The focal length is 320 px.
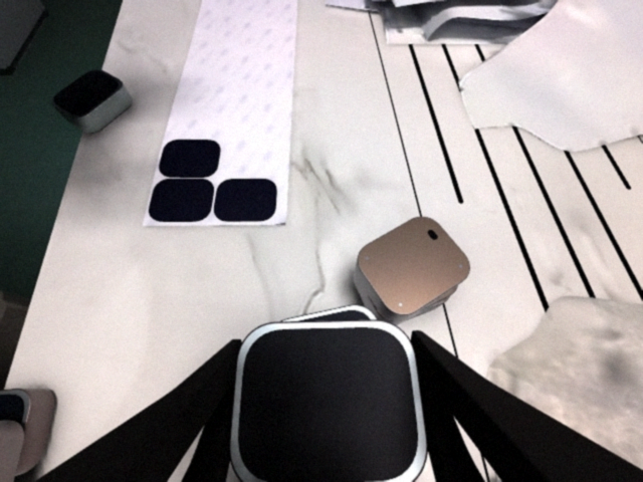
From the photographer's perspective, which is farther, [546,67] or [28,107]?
[28,107]

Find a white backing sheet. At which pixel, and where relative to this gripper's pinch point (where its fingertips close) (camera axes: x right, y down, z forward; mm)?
(255, 132), offset (-63, -140, 190)

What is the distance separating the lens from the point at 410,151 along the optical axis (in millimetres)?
292

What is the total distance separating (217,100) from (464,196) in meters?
0.25

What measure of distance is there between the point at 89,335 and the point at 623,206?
1.404 feet

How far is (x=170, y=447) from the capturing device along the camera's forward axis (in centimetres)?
6.2

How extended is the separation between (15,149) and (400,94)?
1.60m

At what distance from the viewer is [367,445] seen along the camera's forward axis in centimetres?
9.0

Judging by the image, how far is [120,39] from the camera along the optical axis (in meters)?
0.36

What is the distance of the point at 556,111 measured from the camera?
29.9cm

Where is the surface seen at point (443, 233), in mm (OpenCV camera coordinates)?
(73, -4, 190)

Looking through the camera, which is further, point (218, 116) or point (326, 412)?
point (218, 116)

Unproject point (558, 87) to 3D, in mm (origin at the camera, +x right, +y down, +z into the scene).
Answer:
(226, -147, 304)

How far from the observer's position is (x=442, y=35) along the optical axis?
1.176 ft

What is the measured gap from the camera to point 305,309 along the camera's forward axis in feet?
0.76

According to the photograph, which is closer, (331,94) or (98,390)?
(98,390)

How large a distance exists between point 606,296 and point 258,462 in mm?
269

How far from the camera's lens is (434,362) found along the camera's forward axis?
8.4cm
